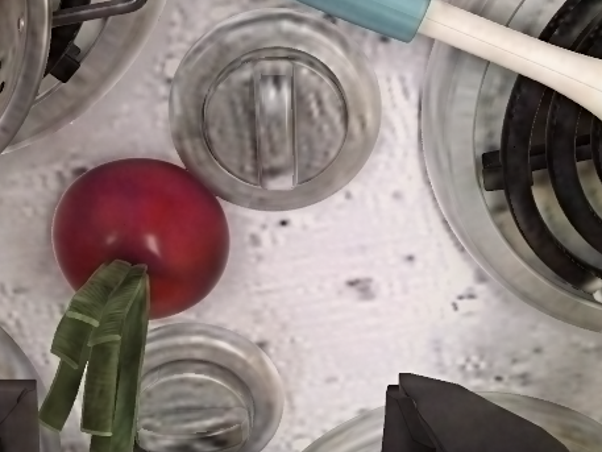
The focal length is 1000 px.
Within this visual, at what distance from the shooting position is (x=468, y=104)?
24.8 centimetres

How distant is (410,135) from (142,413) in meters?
0.11

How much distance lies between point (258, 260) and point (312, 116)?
0.05 m

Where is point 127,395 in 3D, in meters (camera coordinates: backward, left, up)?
(-0.230, 0.040, -0.039)

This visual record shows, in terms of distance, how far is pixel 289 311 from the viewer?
0.947ft

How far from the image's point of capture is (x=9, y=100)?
196mm

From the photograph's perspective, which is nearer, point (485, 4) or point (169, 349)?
point (485, 4)

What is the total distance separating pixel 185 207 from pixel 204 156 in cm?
1.4

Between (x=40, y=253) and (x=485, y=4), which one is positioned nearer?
(x=485, y=4)

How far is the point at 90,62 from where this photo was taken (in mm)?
238

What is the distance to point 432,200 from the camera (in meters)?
0.27

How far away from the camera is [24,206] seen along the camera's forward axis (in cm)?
27.0

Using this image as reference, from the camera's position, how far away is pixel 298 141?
0.825ft

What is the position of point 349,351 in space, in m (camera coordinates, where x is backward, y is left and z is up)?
(-0.296, -0.014, -0.037)

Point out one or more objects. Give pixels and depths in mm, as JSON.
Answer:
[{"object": "radish", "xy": [167, 228], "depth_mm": 255}, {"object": "stove knob", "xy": [196, 411], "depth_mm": 288}]

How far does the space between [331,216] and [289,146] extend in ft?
0.13

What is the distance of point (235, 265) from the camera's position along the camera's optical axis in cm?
28.1

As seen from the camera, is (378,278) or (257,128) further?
(378,278)
